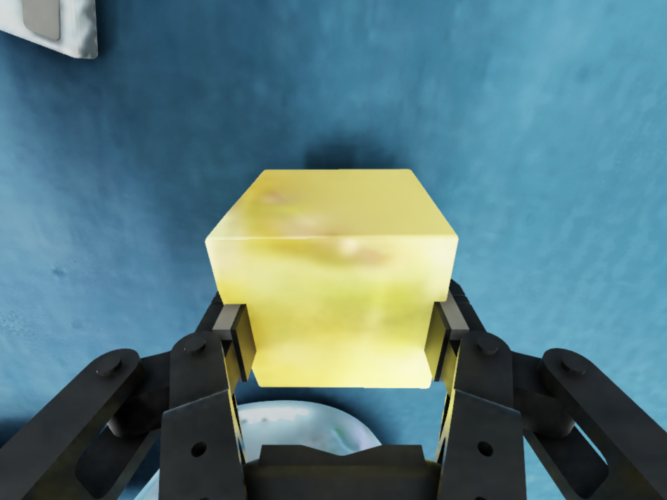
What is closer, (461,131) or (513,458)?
(513,458)

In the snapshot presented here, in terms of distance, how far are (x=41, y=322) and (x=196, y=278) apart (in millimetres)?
126

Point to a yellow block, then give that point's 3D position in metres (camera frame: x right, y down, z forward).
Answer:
(349, 289), at (0.005, 0.012, 0.094)

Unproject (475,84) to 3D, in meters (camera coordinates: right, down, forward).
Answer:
(0.066, -0.077, 0.144)

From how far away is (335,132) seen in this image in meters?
0.16

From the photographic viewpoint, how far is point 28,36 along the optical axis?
0.13 meters

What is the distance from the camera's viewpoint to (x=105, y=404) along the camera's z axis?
0.219 ft

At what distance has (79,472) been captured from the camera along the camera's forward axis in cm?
7.3

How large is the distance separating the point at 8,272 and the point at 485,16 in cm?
30.5

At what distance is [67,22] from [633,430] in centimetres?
21.4

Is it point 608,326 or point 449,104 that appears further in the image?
point 608,326

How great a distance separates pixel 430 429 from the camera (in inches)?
11.08

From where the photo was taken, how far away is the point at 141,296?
0.21 m

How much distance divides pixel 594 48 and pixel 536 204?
0.07 meters

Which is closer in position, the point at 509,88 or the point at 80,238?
the point at 509,88

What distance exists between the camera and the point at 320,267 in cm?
8.9

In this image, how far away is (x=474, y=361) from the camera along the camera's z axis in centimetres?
7.5

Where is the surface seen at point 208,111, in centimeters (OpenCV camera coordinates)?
(-6.1, -6.7, 15.2)
